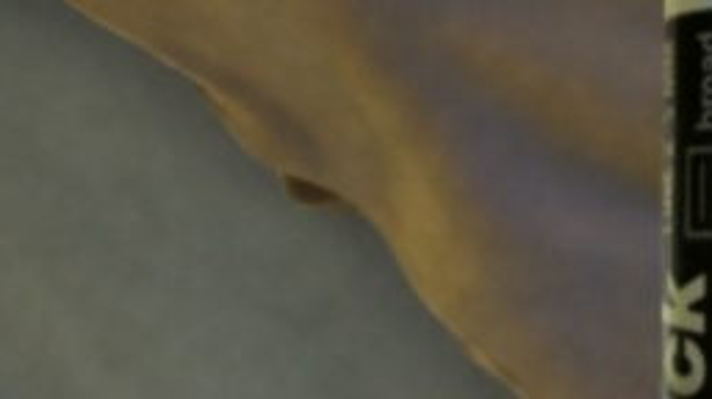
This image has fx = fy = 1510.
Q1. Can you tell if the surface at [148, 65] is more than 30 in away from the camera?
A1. Nope.

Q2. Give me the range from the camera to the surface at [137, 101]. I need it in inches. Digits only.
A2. 13.1

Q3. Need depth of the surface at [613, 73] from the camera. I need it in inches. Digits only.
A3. 9.9

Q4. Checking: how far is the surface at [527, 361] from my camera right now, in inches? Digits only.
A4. 11.6

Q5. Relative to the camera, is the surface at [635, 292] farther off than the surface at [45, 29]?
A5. Nope.

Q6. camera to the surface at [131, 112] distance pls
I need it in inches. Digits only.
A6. 13.2

